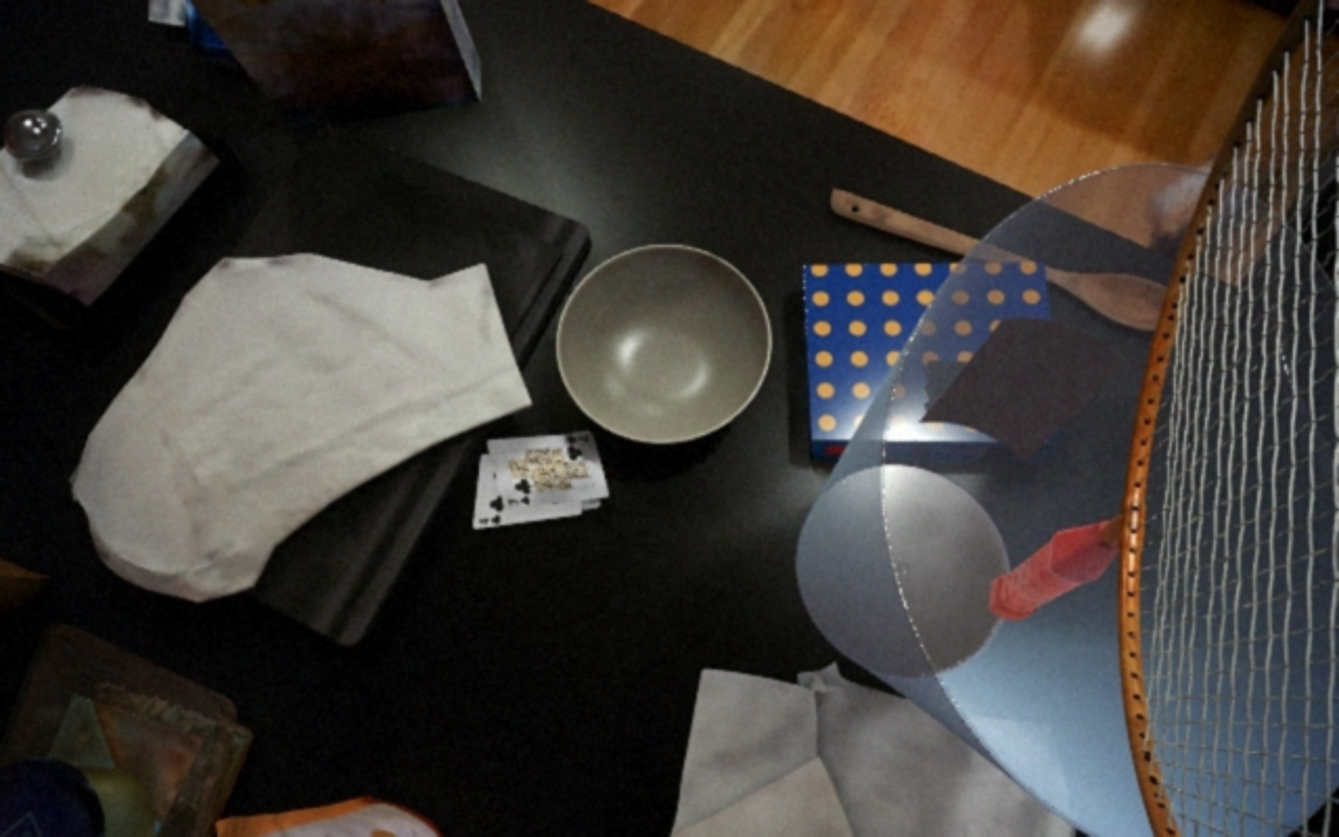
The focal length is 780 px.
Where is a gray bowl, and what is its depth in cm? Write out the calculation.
Pixel: (634, 356)
Edges: (556, 345), (772, 345)
Apparent size = 772 - 556 = 216 px
Physical size ≈ 16.8 cm
Depth = focal length × physical size / apparent size = 780 × 16.8 / 216 = 60.7 cm
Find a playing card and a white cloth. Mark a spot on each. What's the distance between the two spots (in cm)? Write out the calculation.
Playing card: at (551, 463), depth ≈ 62.0 cm
White cloth: at (291, 379), depth ≈ 58.3 cm
Difference in the image plane ≈ 19.9 cm
Depth difference = 62.0 - 58.3 = 3.7 cm
Total distance = √(difference in the image plane² + depth difference²) = √(19.9² + 3.7²) = 20.2 cm
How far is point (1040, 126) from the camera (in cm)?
159.2
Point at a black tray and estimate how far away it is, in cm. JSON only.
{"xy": [134, 279], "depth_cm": 68.4}
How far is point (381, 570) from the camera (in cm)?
58.9
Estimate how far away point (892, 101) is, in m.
1.626
